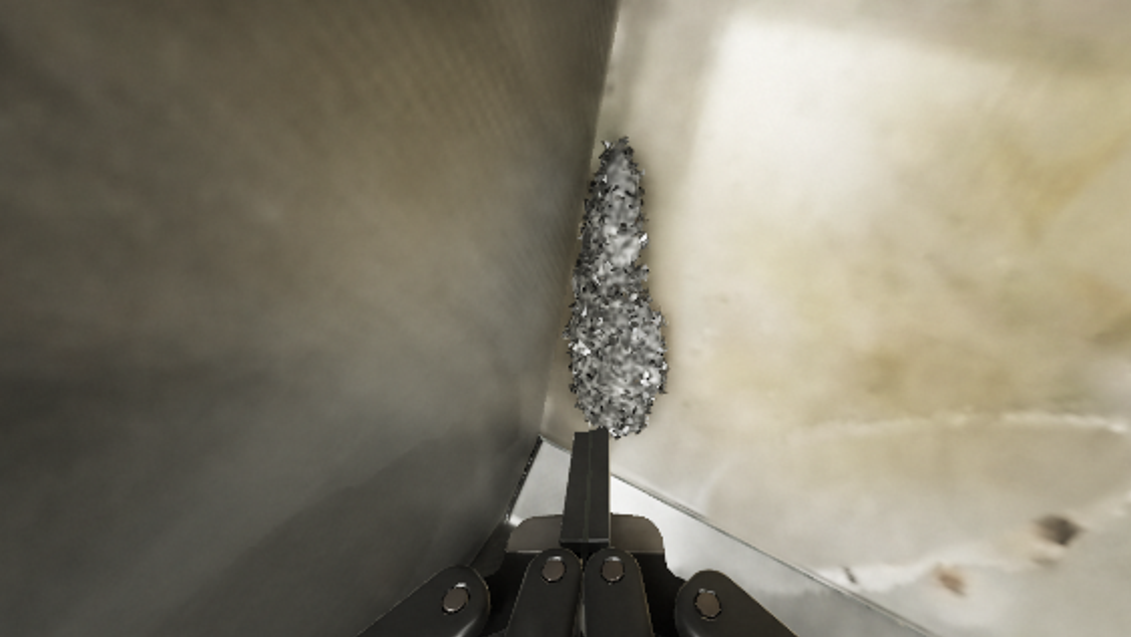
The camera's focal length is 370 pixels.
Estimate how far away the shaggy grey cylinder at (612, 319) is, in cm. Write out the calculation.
Actual size ≈ 13.7 cm
Edges: (591, 180), (630, 432)
Size in the image = √((630 − 591)² + (432 − 180)²) = 255 px
Depth = focal length × actual size ÷ size in the image = 370 × 13.7 ÷ 255 = 19.9 cm
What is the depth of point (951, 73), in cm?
13.1
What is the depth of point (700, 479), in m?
0.222
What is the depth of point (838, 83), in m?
0.143
